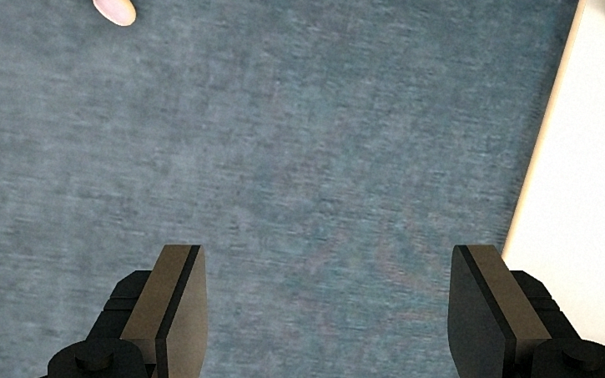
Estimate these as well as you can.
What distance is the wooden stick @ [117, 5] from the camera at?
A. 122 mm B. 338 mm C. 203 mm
B.
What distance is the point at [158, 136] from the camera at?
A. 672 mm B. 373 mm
B.
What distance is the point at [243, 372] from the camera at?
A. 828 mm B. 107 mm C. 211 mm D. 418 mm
D.
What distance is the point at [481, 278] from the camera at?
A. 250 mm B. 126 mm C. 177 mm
B.
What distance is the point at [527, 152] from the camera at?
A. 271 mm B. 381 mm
B.
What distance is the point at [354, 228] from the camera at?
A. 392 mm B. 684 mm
A.
